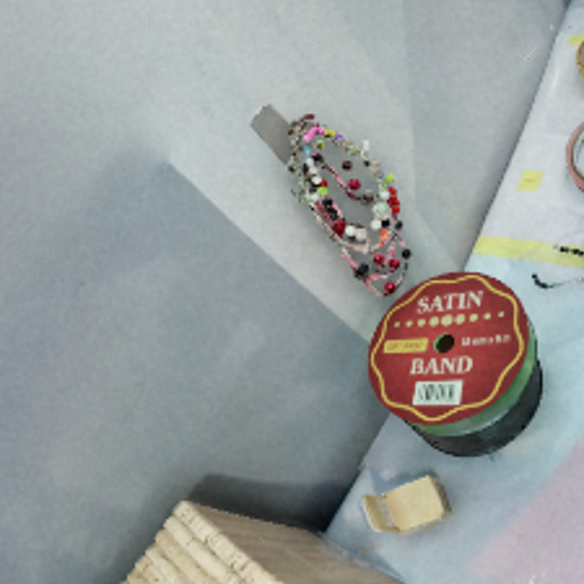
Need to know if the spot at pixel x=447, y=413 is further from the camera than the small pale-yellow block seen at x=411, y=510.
no

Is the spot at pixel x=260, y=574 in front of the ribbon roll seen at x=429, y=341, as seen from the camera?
yes

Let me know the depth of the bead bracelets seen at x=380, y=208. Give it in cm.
around 25.1 cm

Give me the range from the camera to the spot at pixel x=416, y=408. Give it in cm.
around 24.1 cm

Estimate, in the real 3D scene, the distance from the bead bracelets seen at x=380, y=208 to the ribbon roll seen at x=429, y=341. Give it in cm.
around 7.5 cm

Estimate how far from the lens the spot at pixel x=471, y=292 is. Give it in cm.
around 25.7 cm

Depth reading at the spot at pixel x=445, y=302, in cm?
around 26.4 cm

